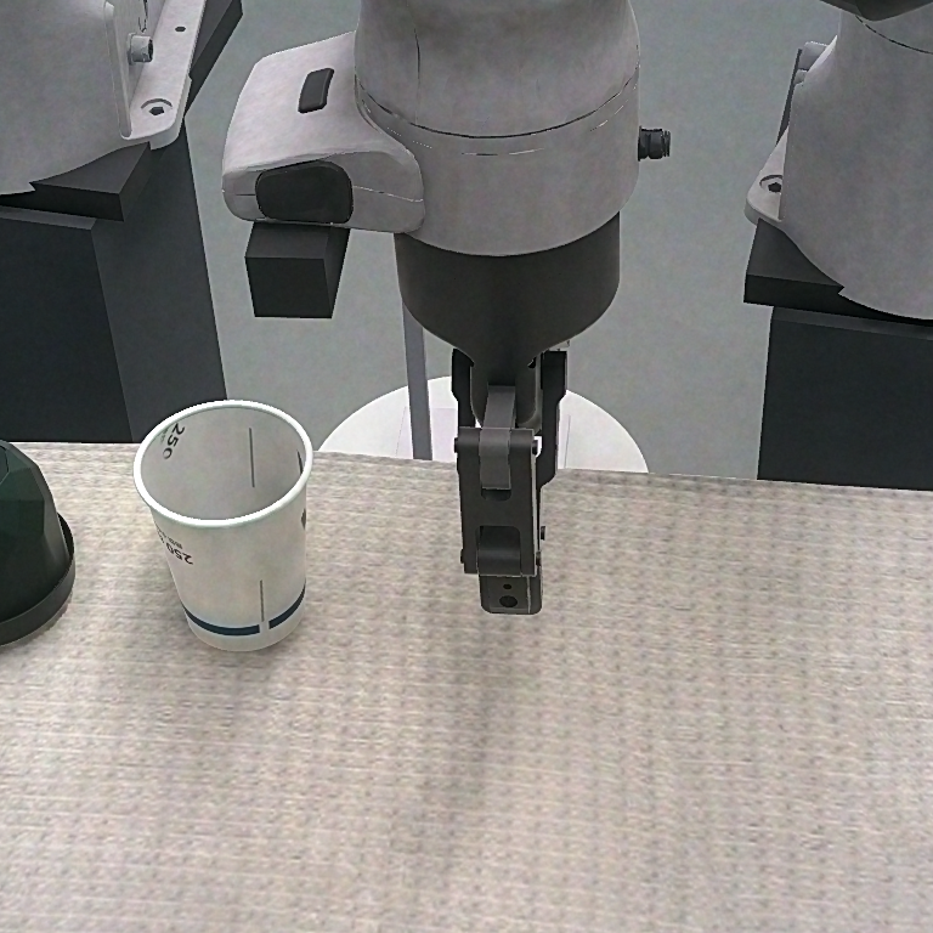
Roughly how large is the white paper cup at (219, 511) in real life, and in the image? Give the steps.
Real span ≈ 10.5 cm
Edges: (212, 646), (226, 401)
Span in the image = √((226 − 212)² + (646 − 401)²) = 245 px
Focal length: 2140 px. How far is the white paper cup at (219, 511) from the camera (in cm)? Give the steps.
Distance = focal length × real span / span in the image = 2140 × 10.5 / 245 = 91.7 cm
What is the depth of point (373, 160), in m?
0.648
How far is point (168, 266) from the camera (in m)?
1.250
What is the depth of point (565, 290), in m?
0.686
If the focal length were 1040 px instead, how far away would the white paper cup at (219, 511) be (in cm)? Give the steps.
Distance = focal length × real span / span in the image = 1040 × 10.5 / 245 = 44.6 cm
